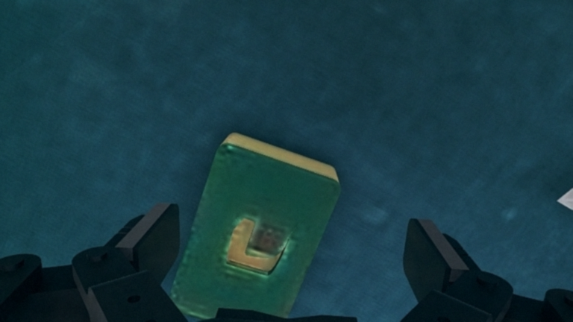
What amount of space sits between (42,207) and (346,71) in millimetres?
217

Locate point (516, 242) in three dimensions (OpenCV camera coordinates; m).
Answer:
(0.150, 0.053, 0.255)

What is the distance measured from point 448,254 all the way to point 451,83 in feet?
0.473

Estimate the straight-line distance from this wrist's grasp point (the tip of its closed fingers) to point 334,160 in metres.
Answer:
0.099

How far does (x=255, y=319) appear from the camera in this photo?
0.084 meters

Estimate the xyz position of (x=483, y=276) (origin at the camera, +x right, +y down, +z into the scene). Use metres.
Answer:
(0.050, 0.029, 0.100)

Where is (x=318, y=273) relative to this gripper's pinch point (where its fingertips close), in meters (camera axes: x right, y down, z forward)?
(0.020, 0.050, 0.113)

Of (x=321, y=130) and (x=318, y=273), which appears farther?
(x=318, y=273)

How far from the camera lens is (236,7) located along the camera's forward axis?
0.726ft

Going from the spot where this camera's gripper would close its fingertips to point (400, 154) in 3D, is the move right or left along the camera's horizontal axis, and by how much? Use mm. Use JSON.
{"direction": "right", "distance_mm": 68}

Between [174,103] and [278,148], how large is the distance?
0.227 feet

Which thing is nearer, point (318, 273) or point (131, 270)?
point (131, 270)

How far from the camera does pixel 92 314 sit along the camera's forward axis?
0.276ft

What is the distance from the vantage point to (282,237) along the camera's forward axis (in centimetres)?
22.2

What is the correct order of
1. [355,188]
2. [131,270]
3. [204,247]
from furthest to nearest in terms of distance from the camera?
[355,188] → [204,247] → [131,270]

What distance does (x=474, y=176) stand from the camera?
24.4cm

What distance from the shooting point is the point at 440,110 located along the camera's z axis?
0.766ft

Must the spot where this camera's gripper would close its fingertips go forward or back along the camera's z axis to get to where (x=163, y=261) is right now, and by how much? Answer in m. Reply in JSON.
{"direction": "back", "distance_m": 0.021}

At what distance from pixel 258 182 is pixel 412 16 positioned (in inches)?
5.01

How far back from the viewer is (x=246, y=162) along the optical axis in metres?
0.210

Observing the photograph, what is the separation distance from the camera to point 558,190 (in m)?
0.244

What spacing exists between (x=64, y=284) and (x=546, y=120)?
25.7 cm

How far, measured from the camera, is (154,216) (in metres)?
0.130

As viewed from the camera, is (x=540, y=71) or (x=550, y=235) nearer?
(x=540, y=71)

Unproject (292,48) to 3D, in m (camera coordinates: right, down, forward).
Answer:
(0.003, -0.066, 0.226)

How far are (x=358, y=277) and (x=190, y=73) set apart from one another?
6.79 inches

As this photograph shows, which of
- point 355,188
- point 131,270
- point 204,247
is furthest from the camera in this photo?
point 355,188
